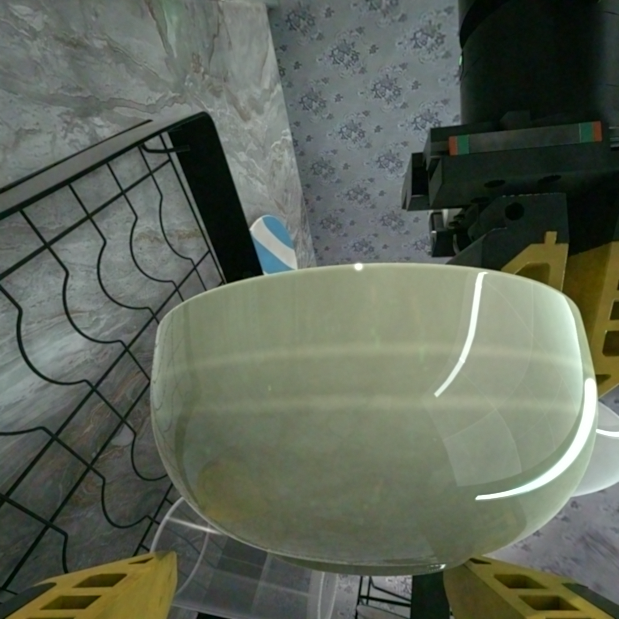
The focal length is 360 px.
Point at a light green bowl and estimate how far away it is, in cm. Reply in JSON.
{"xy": [354, 441], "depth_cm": 7.0}
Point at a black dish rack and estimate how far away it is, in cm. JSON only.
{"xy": [216, 178], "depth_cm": 30.6}
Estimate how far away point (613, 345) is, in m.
0.130
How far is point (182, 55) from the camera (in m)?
0.351
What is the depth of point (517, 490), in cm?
7.5
